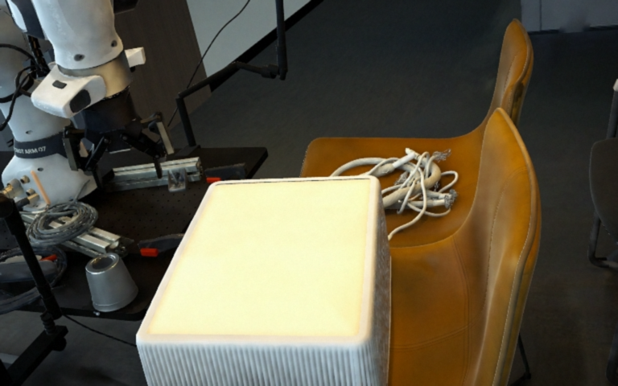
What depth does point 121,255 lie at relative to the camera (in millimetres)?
1183

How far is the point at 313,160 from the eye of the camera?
1454 millimetres

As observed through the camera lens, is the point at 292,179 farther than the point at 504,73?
No

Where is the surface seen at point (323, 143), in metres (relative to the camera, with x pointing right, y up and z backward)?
(0.035, 0.115, -1.486)

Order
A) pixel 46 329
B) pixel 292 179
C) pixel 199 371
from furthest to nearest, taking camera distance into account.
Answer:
pixel 46 329 → pixel 292 179 → pixel 199 371

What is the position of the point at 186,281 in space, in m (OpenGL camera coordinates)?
(-0.157, -0.113, -0.819)

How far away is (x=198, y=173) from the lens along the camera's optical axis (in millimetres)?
1406

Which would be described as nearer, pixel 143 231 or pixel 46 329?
pixel 46 329

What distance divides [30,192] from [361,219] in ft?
2.472

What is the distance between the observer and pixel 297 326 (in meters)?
0.724

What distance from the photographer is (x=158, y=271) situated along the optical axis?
3.740 feet

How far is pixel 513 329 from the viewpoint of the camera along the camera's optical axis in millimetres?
625

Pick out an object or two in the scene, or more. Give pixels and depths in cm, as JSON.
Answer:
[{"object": "ribbed white rope", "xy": [442, 200], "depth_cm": 119.9}, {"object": "thick white rope", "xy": [411, 155], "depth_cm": 133.3}, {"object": "thin white cord", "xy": [423, 186], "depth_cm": 121.6}, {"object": "steel cup", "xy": [121, 289], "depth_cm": 105.6}]

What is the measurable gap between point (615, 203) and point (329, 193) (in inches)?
36.37

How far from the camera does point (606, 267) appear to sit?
2.028m

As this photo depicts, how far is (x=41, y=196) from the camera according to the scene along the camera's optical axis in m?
1.296

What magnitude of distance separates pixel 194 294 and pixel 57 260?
527mm

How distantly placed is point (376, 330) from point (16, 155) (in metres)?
0.883
